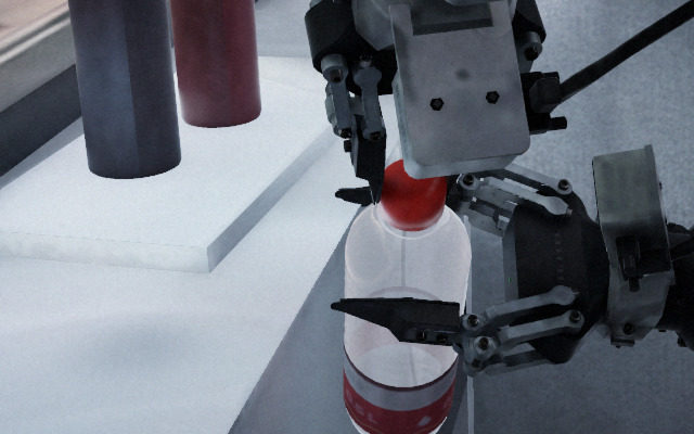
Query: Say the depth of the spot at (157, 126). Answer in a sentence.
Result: The picture puts the spot at (157, 126) at a depth of 38.4 inches.
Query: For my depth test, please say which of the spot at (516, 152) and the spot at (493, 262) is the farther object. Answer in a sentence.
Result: Looking at the spot at (516, 152) and the spot at (493, 262), the one further back is the spot at (493, 262).
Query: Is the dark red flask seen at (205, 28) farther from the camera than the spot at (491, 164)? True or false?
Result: true
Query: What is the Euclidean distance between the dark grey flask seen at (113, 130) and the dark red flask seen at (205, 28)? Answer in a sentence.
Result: Going straight from the dark grey flask seen at (113, 130) to the dark red flask seen at (205, 28) covers 5.2 inches.
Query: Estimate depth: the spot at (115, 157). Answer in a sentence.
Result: From the lens, the spot at (115, 157) is about 38.4 inches away.
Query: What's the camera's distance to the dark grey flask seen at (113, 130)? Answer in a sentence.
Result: The range from the camera to the dark grey flask seen at (113, 130) is 38.1 inches.
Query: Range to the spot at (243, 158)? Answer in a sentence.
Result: The spot at (243, 158) has a depth from the camera of 39.8 inches.
